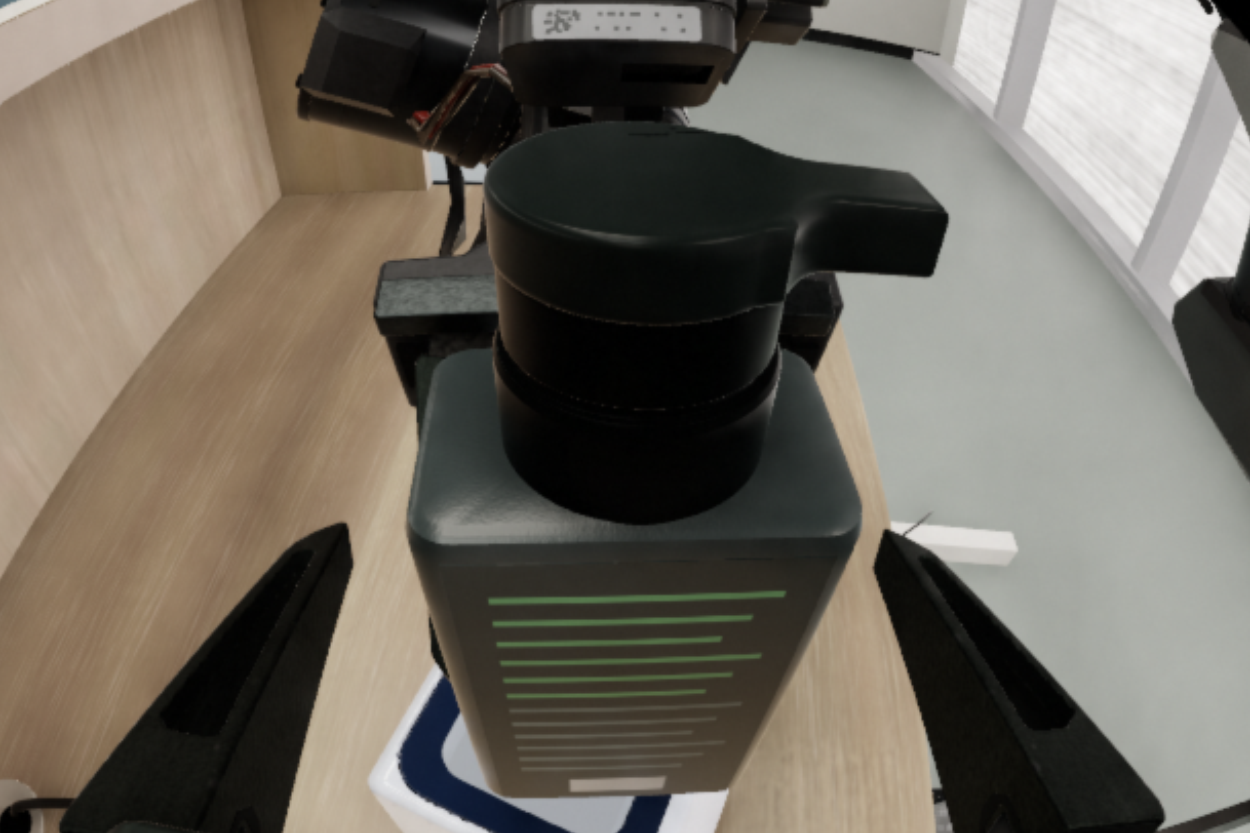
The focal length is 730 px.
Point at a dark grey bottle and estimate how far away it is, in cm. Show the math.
Pixel: (733, 614)
Opposite edges: (416, 573), (843, 573)
Apparent size = 843 - 416 = 427 px
Real size ≈ 5.5 cm
Depth = focal length * real size / apparent size = 730 * 5.5 / 427 = 9.4 cm
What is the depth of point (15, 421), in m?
0.34
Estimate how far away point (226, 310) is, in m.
0.50
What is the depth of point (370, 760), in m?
0.28
